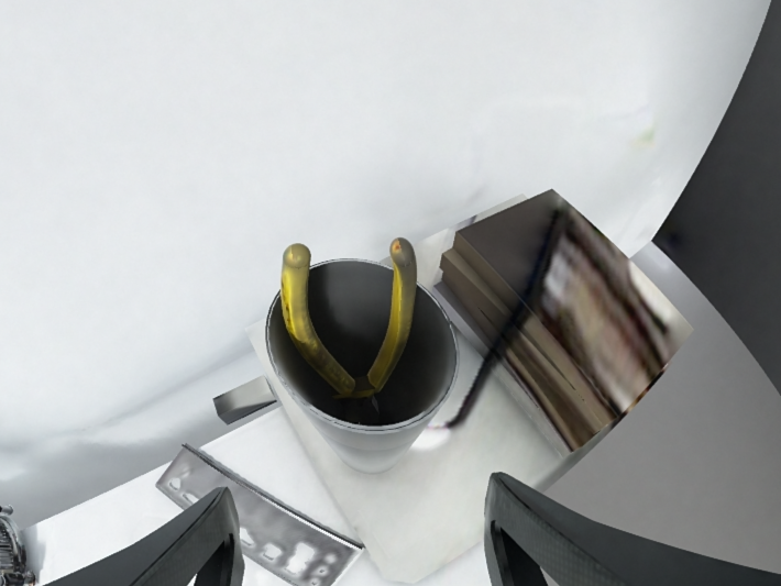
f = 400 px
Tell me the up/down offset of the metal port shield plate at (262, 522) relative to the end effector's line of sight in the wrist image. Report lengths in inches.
Down by 6.4 inches
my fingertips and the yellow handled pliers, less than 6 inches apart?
Yes
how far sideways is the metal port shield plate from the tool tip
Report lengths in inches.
Left by 2.7 inches
